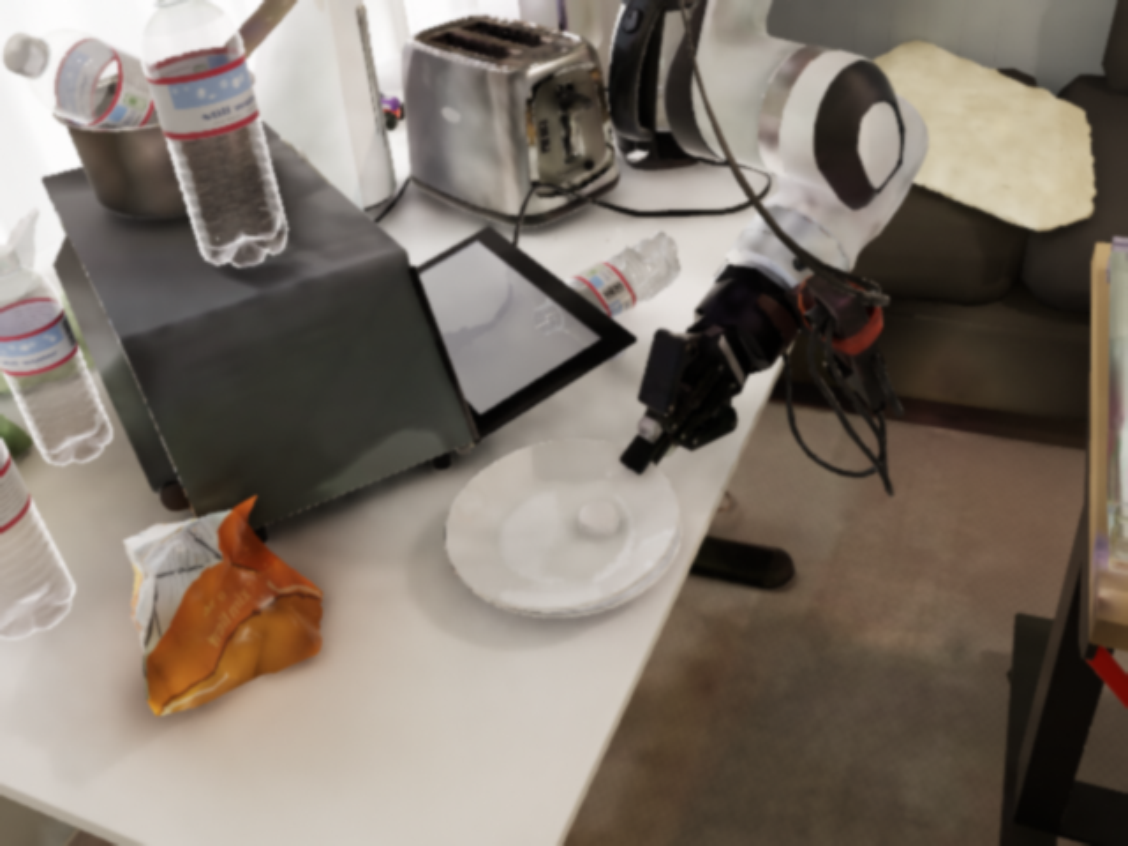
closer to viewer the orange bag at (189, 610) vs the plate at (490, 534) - the orange bag
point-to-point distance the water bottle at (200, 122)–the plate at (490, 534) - 13.5 in
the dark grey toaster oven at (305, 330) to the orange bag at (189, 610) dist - 7.9 in
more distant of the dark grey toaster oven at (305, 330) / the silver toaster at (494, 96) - the silver toaster
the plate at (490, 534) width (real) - 6.7 in
